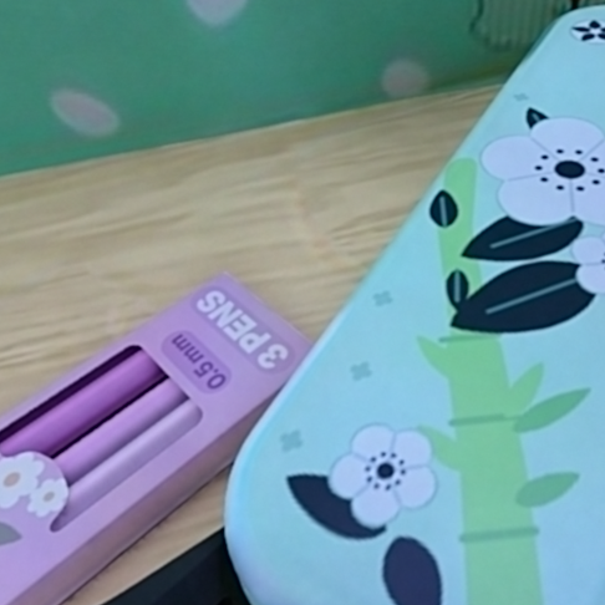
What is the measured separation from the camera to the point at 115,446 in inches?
6.87

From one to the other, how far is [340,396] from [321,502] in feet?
0.067

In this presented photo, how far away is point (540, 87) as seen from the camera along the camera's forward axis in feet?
0.497

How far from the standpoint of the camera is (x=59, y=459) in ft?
0.567

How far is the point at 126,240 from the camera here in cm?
26.4

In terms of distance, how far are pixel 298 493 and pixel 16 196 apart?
263mm

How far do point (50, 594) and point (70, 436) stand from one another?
4.8 cm

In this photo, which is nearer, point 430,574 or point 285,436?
point 430,574

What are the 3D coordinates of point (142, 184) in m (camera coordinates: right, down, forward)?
(-0.070, -0.053, 0.291)

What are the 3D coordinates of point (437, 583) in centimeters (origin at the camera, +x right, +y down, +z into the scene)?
(2.0, 4.2, 7.2)

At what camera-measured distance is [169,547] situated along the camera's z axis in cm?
16.1

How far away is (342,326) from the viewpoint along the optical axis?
0.110 meters

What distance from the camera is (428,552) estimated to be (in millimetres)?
76

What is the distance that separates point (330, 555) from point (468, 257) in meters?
0.069

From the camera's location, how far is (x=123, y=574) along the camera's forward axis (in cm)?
15.9
